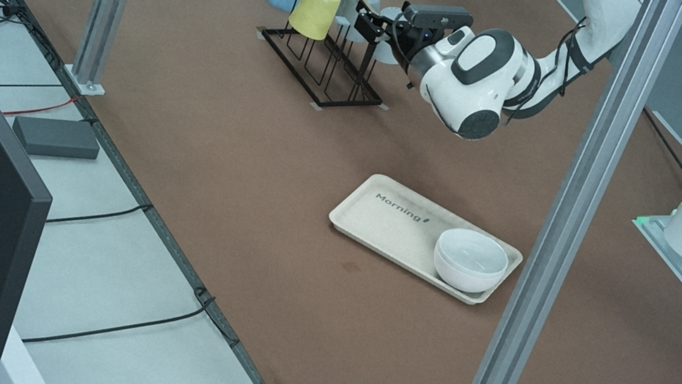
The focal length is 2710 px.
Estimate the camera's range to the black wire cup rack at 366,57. 477 centimetres.
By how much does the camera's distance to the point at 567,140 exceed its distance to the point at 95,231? 71 centimetres.
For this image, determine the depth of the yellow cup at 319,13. 478 centimetres.
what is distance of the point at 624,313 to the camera 456 centimetres.
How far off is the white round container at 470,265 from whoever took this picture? 448 centimetres.
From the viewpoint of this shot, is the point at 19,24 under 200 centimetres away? No.
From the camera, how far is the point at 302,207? 450 centimetres.
